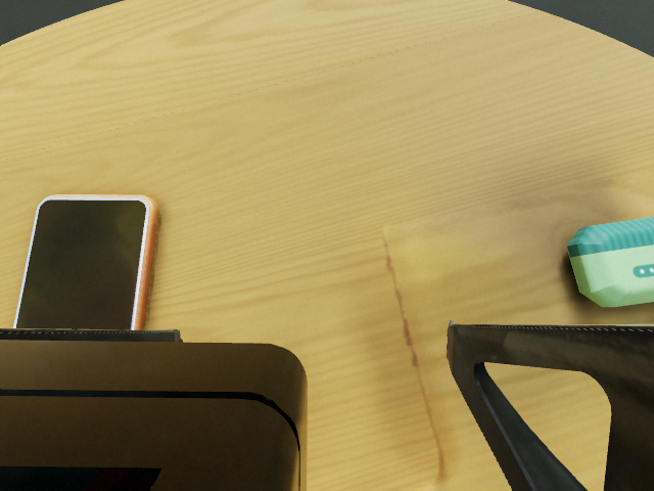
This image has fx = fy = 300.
the surface at (396, 391) camera range: 17.9 cm
far object the surface at (482, 488) vs the surface at (279, 120): the surface at (279, 120)
the surface at (281, 171) depth estimate: 20.7 cm
the surface at (432, 163) distance from lens: 20.2 cm
distance camera to the surface at (298, 11): 22.8 cm
